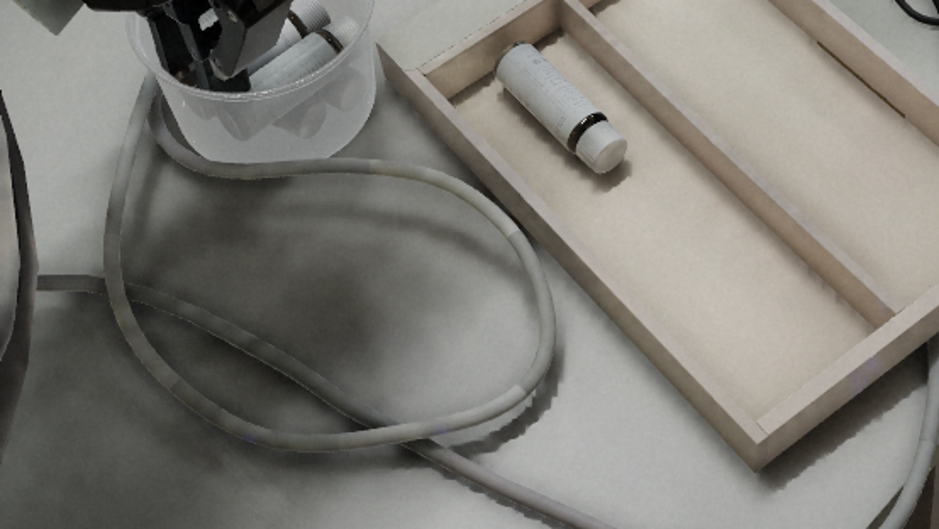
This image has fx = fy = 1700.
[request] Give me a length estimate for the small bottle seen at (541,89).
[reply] 3.2 inches
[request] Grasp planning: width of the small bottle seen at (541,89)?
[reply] 0.9 inches
